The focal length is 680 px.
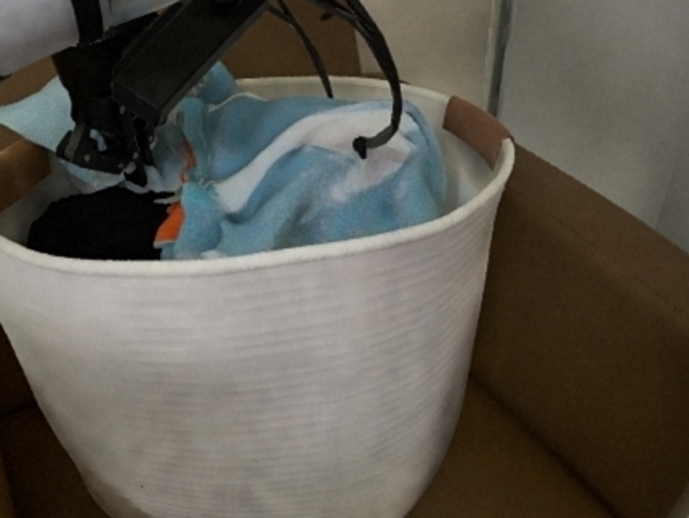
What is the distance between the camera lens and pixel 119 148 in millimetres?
523

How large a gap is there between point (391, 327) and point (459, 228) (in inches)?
2.93

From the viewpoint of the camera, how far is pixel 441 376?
0.50 m

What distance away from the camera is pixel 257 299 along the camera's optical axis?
37.2 cm

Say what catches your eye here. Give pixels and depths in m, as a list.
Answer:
- white basket (337, 366): 0.417 m

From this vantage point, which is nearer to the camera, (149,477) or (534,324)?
(149,477)

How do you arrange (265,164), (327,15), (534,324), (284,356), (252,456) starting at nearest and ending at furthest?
(284,356)
(252,456)
(265,164)
(327,15)
(534,324)

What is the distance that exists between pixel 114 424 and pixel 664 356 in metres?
0.46

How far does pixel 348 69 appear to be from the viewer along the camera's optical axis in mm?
847

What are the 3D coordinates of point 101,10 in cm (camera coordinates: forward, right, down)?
(28.6, -10.9, -11.6)

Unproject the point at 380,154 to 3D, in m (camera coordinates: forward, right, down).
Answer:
(0.483, 0.026, -0.074)

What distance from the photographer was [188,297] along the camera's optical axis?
363mm

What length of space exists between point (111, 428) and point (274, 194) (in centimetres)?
19.5

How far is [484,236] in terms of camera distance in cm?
49.0

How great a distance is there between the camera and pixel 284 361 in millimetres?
404

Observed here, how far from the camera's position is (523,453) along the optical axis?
0.71 m

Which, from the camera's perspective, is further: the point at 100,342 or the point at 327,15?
the point at 327,15

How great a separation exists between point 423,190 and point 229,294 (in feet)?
0.62
